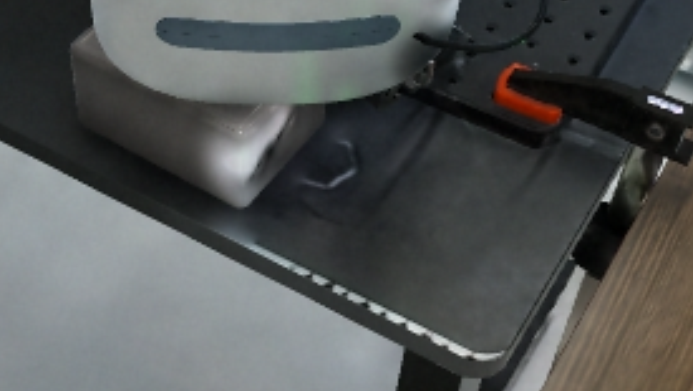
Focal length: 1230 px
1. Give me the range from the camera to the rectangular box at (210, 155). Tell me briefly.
Roughly 0.612 metres from the viewpoint.
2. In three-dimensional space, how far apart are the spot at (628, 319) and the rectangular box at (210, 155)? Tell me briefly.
Around 0.221 metres, point to point.
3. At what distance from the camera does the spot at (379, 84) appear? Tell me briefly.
Estimated at 0.600 metres.
